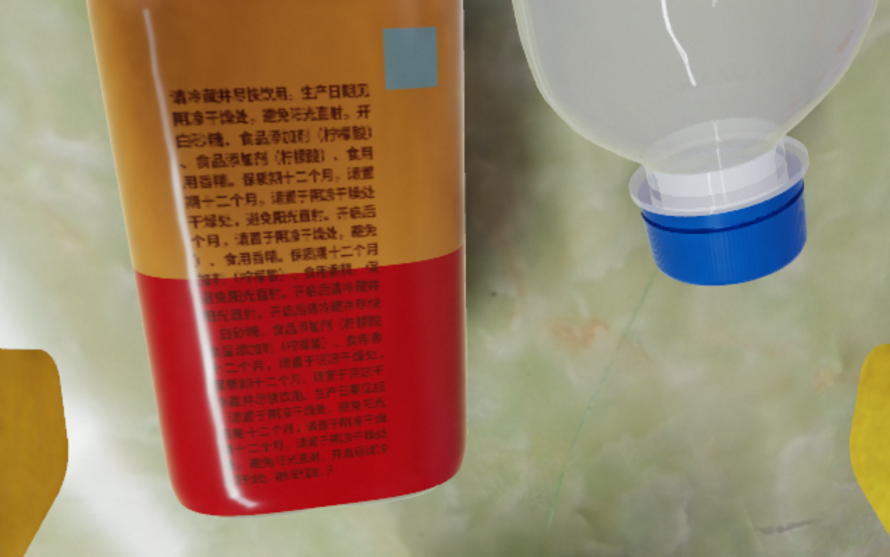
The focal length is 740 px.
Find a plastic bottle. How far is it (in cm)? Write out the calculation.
Location: (308, 242)
Opposite edges: (130, 260), (465, 256)
Apparent span = √((465 − 130)² + (260 − 256)²) = 335 px
Real span ≈ 5.1 cm
Distance from the camera = focal length × real span / apparent span = 740 × 5.1 / 335 = 11.3 cm
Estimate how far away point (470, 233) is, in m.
0.173
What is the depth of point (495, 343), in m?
0.186
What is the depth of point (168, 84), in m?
0.099
